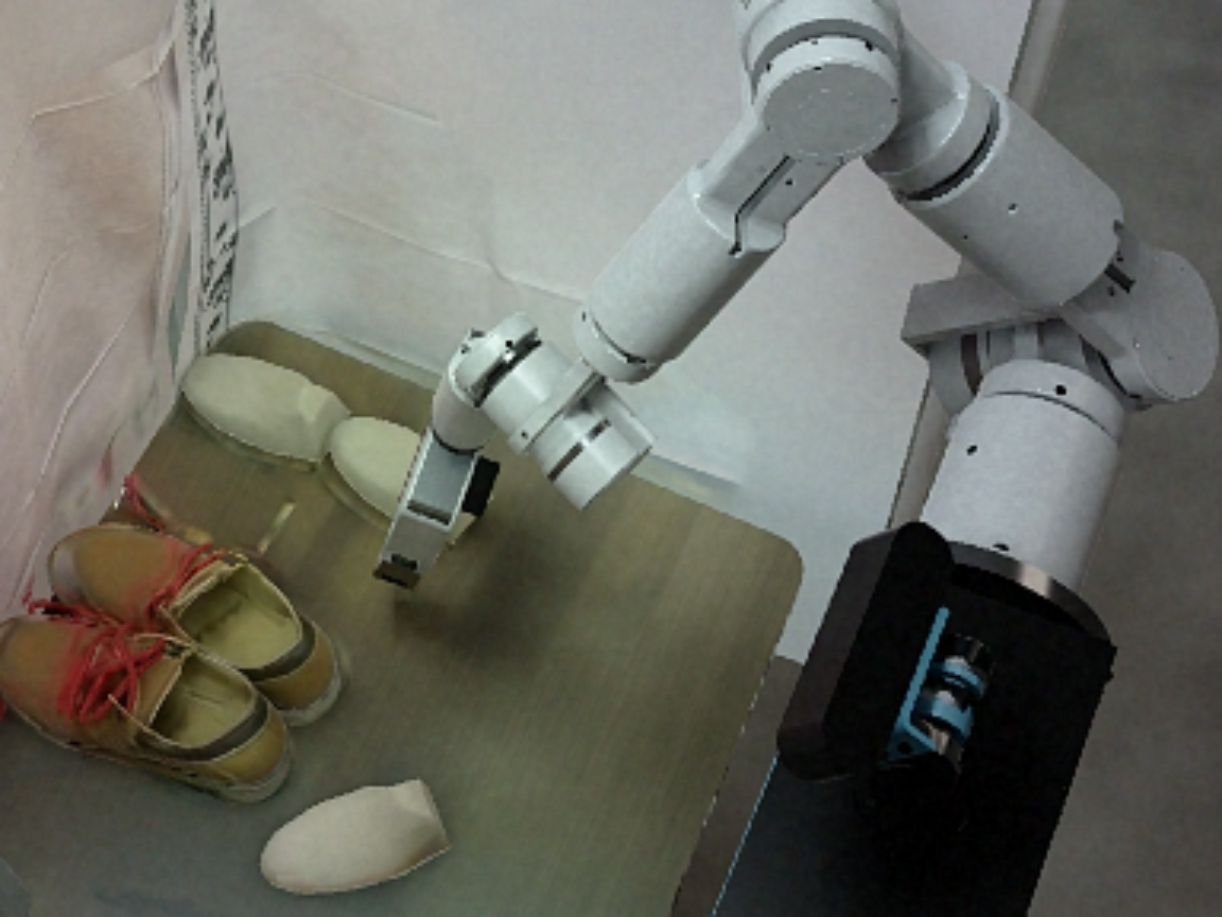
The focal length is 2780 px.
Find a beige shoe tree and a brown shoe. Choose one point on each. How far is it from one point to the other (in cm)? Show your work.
Beige shoe tree: pixel (252, 415), depth ≈ 240.6 cm
Brown shoe: pixel (230, 756), depth ≈ 220.3 cm
Difference in the image plane ≈ 27.3 cm
Depth difference = 240.6 - 220.3 = 20.3 cm
Distance = sqrt(difference in the image plane^2 + depth difference^2) = sqrt(27.3^2 + 20.3^2) = 34.0 cm
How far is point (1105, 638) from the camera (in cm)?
175.5
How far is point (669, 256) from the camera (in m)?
1.71
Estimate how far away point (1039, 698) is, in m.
1.67
